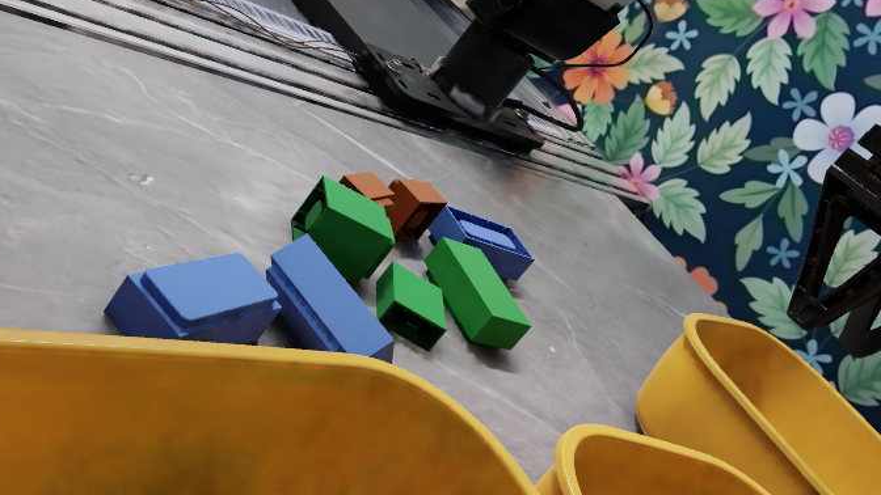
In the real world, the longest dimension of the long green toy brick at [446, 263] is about 0.072 m.
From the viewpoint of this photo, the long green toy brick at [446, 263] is 0.542 m away.
